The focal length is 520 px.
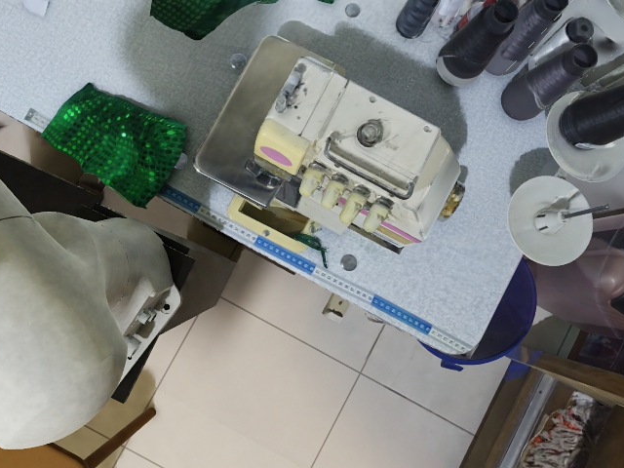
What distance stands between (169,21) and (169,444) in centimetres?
124.2

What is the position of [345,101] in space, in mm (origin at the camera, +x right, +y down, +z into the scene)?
(39, -153, 599)

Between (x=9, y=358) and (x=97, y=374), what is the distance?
50 millimetres

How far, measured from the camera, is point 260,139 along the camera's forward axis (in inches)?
23.49

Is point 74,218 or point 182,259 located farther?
point 182,259

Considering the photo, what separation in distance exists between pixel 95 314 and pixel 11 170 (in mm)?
833

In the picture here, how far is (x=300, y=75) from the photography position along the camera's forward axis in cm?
57.9

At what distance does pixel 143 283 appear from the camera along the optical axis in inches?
22.72

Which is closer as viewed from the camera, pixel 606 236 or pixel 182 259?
pixel 182 259

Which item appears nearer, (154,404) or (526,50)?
(526,50)

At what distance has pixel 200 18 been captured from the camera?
0.63m

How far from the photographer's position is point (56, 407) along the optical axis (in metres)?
0.29

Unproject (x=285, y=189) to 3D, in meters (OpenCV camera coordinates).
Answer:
(-0.038, -0.062, 0.721)

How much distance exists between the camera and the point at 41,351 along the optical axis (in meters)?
0.29

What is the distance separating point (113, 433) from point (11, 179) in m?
0.82

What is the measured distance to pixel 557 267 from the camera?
50.64 inches

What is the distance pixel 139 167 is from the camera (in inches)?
29.99
